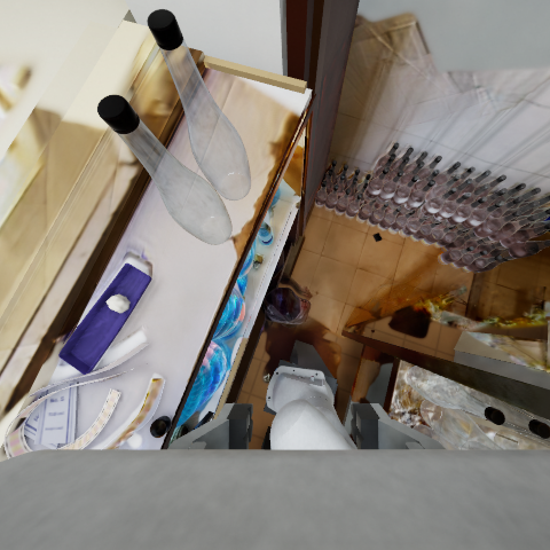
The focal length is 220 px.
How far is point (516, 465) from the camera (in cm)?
6.4
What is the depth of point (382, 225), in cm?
177.4
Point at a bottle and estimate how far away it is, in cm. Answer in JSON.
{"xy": [227, 172], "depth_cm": 39.9}
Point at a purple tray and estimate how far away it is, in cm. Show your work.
Position in the image: (103, 324)
Edges: (91, 308), (122, 329)
Size in pixels = sqrt((122 - 91)^2 + (329 - 308)^2) = 37 px
Physical size ≈ 7.8 cm
Distance from the camera = focal length * physical size / size in pixels = 220 * 7.8 / 37 = 46.4 cm
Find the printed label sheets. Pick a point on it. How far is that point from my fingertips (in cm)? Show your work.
Where the fingertips would meet: pixel (301, 415), depth ≈ 12.1 cm
Printed label sheets: pixel (54, 414), depth ≈ 42.4 cm
Ahead = object depth - fingertip depth = 42.4 - 12.1 = 30.3 cm
Right of the fingertips ≈ -46.7 cm
Down from the fingertips ≈ 19.3 cm
Distance = sqrt(ahead^2 + right^2 + down^2) = sqrt(30.3^2 + (-46.7)^2 + 19.3^2) = 58.9 cm
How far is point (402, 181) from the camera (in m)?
1.443
